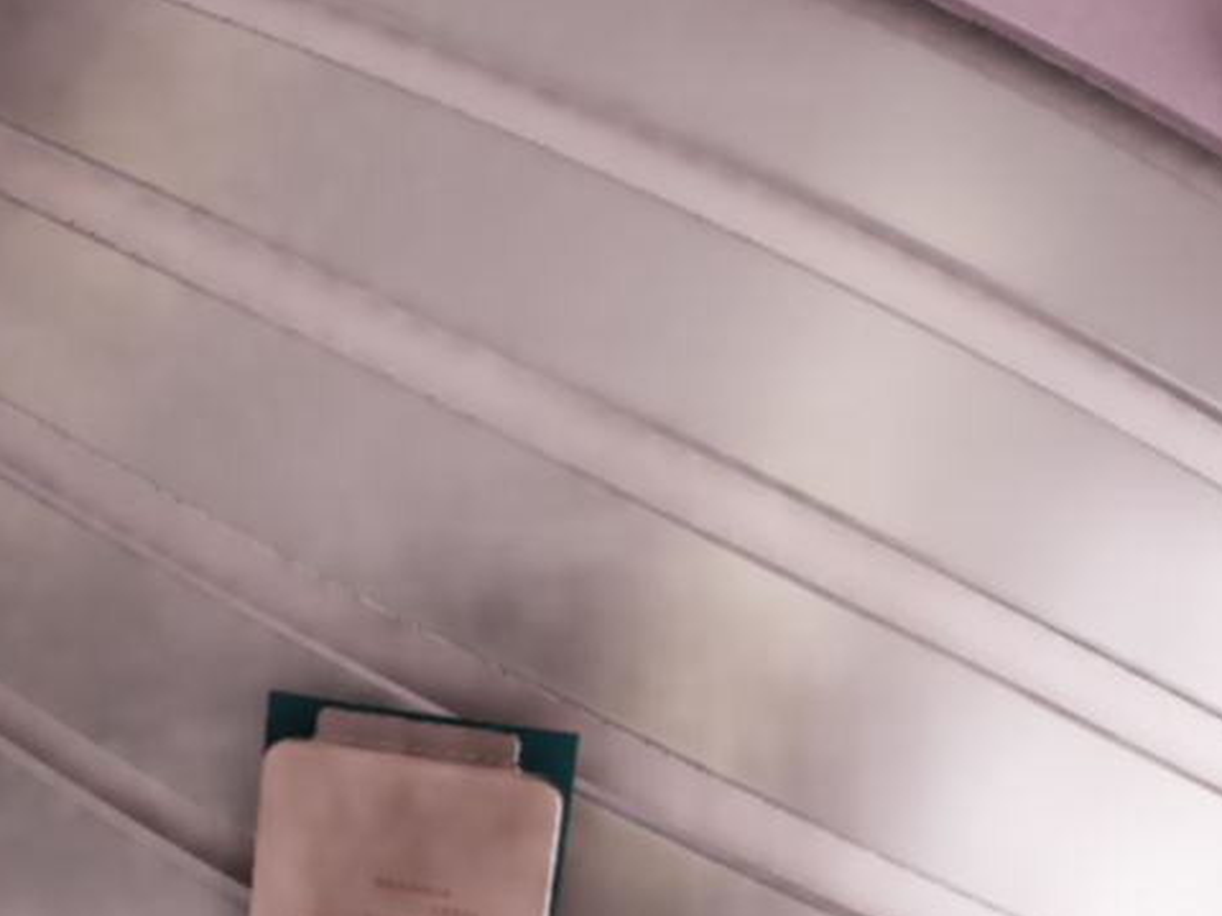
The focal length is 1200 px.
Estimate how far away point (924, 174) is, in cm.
16.2
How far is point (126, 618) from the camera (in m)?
0.174
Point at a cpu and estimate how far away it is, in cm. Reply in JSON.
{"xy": [391, 833], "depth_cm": 16.2}
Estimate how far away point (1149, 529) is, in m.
0.155
